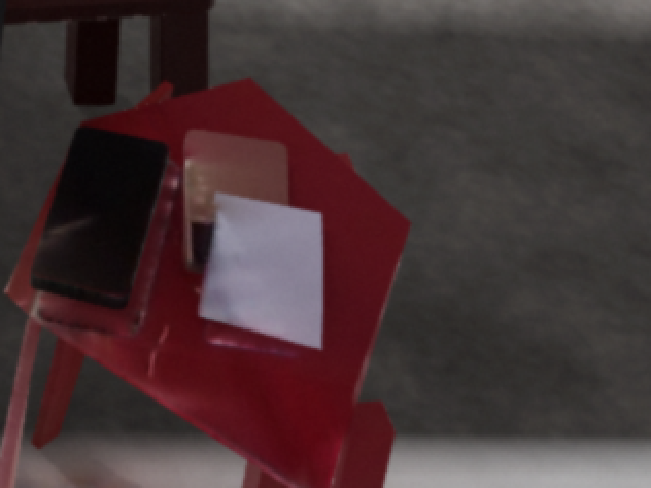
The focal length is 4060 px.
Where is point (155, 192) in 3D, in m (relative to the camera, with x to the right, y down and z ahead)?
(-0.109, -0.033, 2.610)

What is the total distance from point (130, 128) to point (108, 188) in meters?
0.079

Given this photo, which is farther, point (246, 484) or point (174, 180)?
point (246, 484)

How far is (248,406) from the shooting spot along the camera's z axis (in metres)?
2.505

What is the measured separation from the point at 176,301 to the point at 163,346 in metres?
0.044

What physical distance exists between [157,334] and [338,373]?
11.5 centimetres

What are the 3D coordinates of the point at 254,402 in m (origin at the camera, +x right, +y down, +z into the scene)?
(-0.044, 0.098, 2.506)

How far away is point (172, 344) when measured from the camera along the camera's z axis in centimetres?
251.8

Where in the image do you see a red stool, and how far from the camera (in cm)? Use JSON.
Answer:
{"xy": [221, 377], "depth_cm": 250.9}

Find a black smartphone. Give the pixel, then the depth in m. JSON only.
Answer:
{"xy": [106, 182], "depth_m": 2.610}

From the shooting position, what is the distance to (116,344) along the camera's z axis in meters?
2.512

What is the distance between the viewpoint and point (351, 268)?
259.7cm

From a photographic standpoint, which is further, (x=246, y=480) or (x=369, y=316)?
(x=246, y=480)

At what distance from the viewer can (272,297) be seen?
8.374 feet

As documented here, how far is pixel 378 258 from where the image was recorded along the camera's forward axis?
8.557ft

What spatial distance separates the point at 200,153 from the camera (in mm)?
2648

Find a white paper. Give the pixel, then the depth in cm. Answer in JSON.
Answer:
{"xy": [272, 266], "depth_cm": 257.1}

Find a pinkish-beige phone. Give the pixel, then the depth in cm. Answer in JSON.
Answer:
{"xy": [215, 173], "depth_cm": 263.4}

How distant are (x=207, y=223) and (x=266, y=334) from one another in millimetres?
101

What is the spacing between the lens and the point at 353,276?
2591mm
